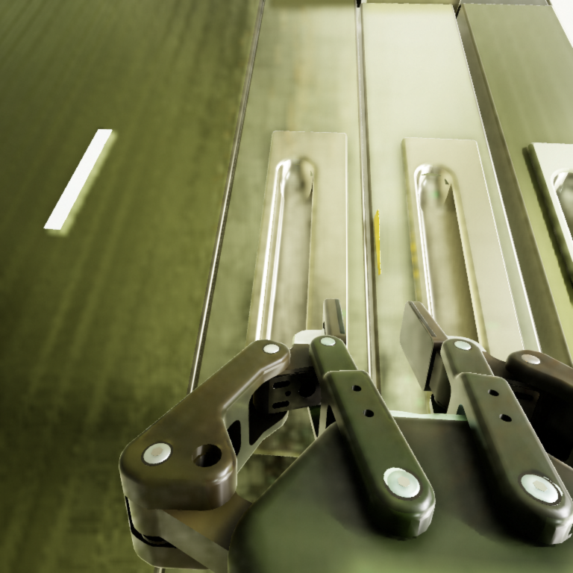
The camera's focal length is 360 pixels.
- Camera-wise, the point at x=506, y=382 or the point at x=548, y=406, which is closer?
- The point at x=506, y=382.
- Camera-wise, the point at x=83, y=344 or the point at x=114, y=86, which is closer?
- The point at x=83, y=344.
- Camera-wise, the point at x=190, y=11 or the point at x=168, y=261, which is closer?
- The point at x=168, y=261.
- How far into the scene is the point at x=45, y=226, counting from the camera? Roughly is fine.
- Maybe 0.22 m.
- Between the point at x=168, y=261 and the point at x=548, y=406, how far is it? Roughly is fine.
- About 0.18 m, straight-line.
- Using depth, how far is the point at x=45, y=226 from the point at x=506, y=382? Roughly is fine.
- approx 0.25 m
